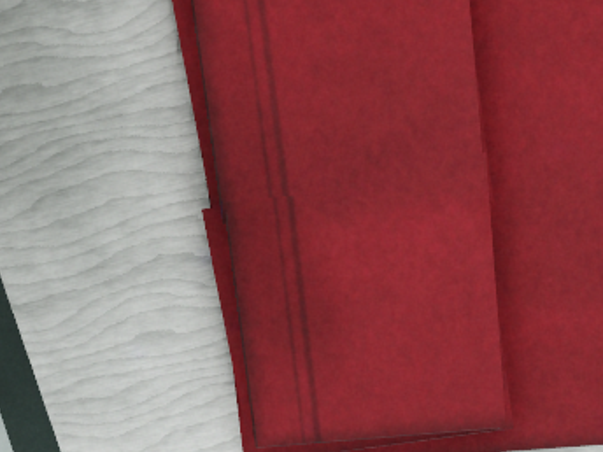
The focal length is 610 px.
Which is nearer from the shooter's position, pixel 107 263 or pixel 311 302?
pixel 311 302

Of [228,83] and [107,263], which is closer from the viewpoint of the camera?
[228,83]

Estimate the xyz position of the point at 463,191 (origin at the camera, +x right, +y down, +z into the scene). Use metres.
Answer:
(0.044, -0.009, 0.161)

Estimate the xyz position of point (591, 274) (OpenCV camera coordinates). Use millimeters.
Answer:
(83, 14, 166)

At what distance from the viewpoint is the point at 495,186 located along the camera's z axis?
16.8cm

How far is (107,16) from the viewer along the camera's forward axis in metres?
0.185

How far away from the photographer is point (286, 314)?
16.9cm

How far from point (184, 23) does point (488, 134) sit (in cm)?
8.9

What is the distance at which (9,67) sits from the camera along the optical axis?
0.189 metres

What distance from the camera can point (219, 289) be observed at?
0.178 metres

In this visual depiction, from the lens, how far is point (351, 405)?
168mm

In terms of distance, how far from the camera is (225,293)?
0.581 ft

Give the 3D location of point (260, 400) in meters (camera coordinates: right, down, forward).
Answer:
(-0.012, 0.050, 0.171)

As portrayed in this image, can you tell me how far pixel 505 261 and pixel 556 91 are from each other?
0.049 metres

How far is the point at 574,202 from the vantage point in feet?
0.545

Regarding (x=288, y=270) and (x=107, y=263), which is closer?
(x=288, y=270)

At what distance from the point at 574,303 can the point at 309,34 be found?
0.344 feet

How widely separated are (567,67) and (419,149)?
47mm

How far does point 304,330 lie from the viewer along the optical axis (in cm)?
16.9

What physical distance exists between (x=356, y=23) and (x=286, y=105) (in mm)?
28
